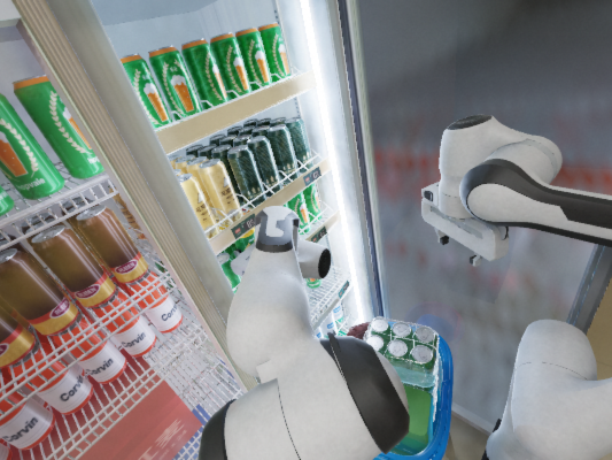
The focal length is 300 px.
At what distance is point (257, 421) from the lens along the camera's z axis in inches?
10.90

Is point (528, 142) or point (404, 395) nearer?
point (404, 395)

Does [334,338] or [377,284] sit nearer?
[334,338]

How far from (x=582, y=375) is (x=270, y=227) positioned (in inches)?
22.28

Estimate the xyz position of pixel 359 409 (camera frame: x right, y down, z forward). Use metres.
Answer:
(0.046, 0.157, 0.262)

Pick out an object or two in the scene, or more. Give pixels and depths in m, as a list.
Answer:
- dark green can [256,145]: 0.796 m
- gold can [214,174]: 0.715 m

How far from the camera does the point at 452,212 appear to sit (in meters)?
0.590

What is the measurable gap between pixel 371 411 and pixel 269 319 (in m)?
0.127

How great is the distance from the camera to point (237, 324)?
12.67 inches

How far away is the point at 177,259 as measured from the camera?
503mm

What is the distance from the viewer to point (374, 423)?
0.261 m

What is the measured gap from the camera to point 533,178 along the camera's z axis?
0.418m

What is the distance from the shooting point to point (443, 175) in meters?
0.573

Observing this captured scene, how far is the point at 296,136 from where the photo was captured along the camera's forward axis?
2.979 ft

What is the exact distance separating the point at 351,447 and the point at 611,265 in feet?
2.334

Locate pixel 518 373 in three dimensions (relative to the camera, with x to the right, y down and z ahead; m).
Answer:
(0.378, 0.255, 0.545)

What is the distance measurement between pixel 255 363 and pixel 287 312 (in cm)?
6.3

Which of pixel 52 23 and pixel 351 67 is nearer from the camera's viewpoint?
pixel 52 23
